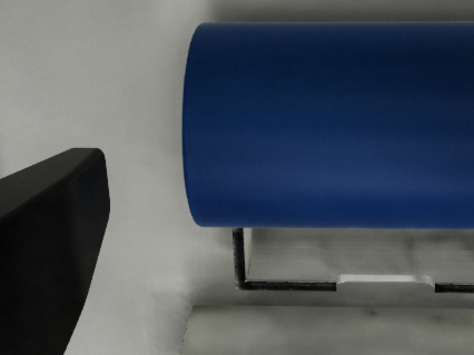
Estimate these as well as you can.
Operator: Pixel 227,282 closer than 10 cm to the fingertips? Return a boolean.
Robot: true
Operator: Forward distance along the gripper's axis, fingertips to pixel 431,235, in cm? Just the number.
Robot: 3.6
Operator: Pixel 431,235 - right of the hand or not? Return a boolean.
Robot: true
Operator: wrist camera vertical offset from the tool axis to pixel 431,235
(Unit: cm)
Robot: 3.0 down
